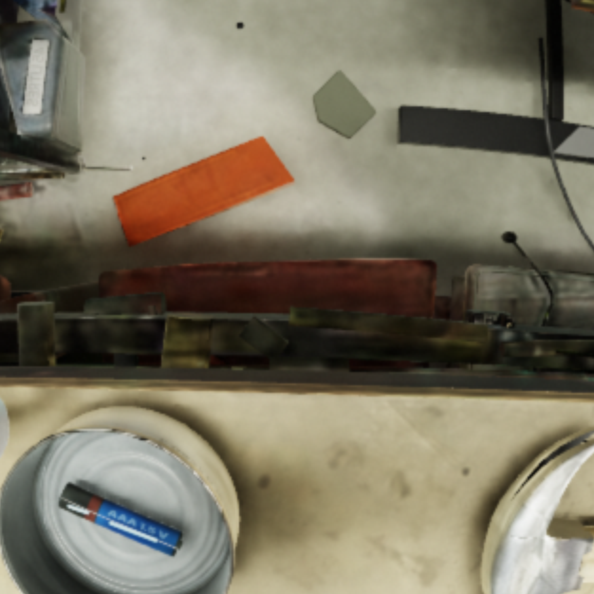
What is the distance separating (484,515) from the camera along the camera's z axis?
0.220 metres

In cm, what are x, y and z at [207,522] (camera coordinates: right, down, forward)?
(-3.4, 8.4, 21.9)

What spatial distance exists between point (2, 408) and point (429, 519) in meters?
0.157

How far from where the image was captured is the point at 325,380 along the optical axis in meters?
0.251

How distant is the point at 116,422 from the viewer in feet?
0.638

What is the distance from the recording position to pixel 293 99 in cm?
110.8

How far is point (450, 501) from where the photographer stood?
0.722 ft

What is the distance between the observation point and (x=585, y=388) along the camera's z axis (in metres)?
0.252

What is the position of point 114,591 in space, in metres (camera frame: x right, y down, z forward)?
(-0.075, 0.117, 0.222)

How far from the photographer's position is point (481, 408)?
217 mm

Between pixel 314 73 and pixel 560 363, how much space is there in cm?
86.8

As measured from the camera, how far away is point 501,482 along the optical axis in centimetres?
21.9

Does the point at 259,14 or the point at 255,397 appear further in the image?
the point at 259,14

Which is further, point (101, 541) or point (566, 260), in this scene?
point (566, 260)

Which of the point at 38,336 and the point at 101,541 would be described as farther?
the point at 38,336

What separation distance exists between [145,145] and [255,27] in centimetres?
30.0

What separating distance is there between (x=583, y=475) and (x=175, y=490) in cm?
15.9
